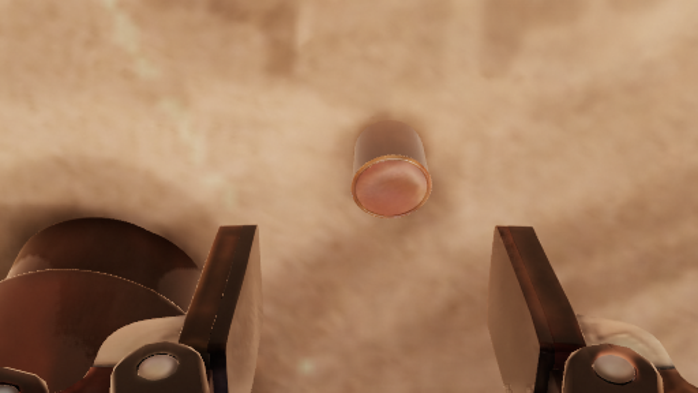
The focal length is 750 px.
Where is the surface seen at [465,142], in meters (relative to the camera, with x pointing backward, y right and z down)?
(-0.199, 0.031, -0.014)

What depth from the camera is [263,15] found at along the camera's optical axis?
17.9cm

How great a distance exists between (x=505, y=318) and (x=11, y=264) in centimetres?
16.7

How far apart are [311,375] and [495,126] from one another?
110 mm

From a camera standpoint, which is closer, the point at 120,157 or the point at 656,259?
the point at 120,157

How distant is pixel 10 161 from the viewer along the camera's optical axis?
207 mm

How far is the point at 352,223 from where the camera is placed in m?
0.22

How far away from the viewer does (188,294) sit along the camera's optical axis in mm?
220

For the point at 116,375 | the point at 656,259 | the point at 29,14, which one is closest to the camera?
the point at 116,375

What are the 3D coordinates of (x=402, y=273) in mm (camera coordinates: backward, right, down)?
(-225, 16, 23)

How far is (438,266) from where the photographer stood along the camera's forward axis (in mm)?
227

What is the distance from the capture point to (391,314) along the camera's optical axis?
241 millimetres

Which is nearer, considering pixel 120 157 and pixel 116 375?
pixel 116 375

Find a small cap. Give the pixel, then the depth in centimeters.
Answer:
(400, 158), 18.5 centimeters

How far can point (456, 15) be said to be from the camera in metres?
0.18

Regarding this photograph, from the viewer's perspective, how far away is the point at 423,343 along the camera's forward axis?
0.25 metres

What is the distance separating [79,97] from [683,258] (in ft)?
0.58

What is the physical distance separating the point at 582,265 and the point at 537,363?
13.2cm
